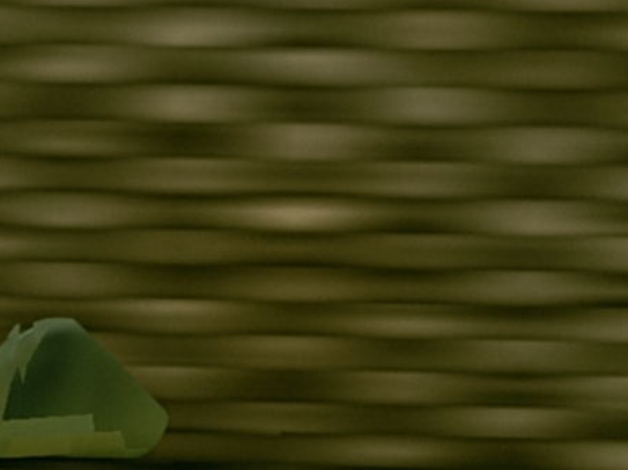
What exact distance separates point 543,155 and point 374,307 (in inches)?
2.32

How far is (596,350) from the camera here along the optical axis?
0.442 metres

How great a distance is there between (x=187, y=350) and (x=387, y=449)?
6.0 cm

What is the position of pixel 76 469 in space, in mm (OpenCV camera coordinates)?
(-65, 64, 458)

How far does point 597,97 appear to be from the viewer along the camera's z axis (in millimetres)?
422

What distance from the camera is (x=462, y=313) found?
1.444ft

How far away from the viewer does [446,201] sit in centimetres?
43.1

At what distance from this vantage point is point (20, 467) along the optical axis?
0.458m

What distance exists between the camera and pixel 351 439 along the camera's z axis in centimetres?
45.2

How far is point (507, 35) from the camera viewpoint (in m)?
0.417

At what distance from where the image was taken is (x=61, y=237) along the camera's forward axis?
1.432 feet

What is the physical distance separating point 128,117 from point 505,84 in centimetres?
9.4

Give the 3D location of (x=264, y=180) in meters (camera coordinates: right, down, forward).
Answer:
(-0.013, -0.014, 0.430)

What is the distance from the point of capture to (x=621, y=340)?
0.441 metres

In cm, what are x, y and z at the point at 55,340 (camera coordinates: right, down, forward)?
(-6.8, 2.8, 44.5)

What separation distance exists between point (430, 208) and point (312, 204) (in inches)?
1.18
